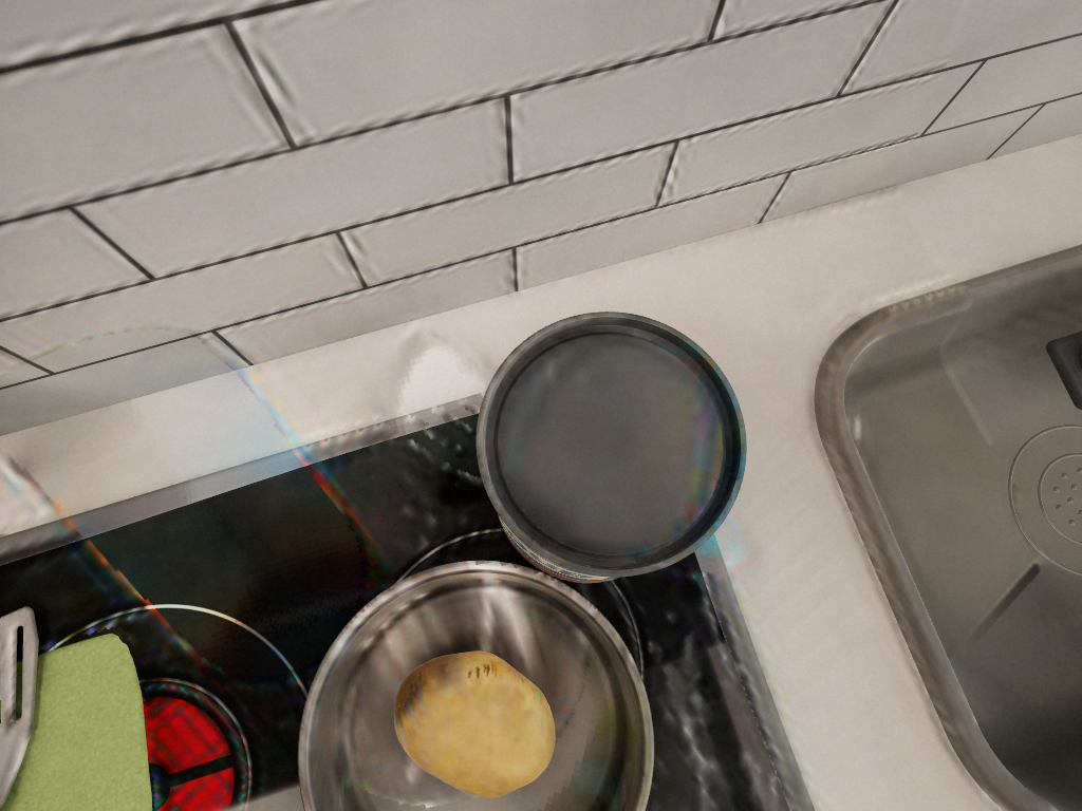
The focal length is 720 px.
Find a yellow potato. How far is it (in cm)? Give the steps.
Location: (452, 713)
Edge pixels: (409, 673), (539, 773)
Size in pixels = √((539 − 409)² + (773 − 673)²) = 164 px
Actual size ≈ 4.7 cm
Distance from the camera = focal length × actual size / size in pixels = 720 × 4.7 / 164 = 20.6 cm
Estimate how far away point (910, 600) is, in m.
0.241
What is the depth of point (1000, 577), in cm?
30.1
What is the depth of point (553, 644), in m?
0.236
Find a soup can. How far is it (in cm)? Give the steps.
Location: (605, 486)
Edge pixels: (568, 316), (653, 571)
Size in pixels = √((653 − 568)² + (571 − 316)²) = 269 px
Actual size ≈ 6.4 cm
Distance from the camera = focal length × actual size / size in pixels = 720 × 6.4 / 269 = 17.1 cm
